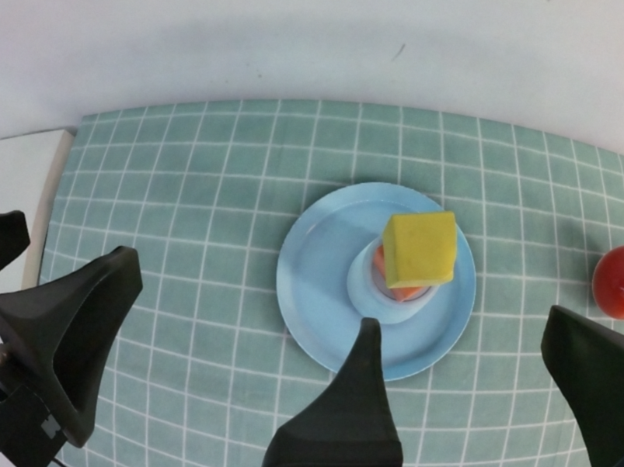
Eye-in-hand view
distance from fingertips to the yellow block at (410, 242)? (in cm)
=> Looks like 5.4 cm.
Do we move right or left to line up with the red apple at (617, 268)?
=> Hmm, right.
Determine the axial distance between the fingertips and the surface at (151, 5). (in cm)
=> Still 16.5 cm.
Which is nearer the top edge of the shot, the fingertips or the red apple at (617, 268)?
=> The red apple at (617, 268) is nearer the top of the shot than the fingertips.
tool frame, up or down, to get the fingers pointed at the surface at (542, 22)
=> It's up.
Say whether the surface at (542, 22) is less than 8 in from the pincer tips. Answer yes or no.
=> No.
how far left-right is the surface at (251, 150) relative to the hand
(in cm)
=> Looks like 15.0 cm to the left.
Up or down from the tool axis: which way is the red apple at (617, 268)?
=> Go down.
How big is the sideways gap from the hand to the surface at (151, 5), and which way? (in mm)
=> Best guess: 220 mm to the left.
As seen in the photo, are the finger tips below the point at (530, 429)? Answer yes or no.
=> No.
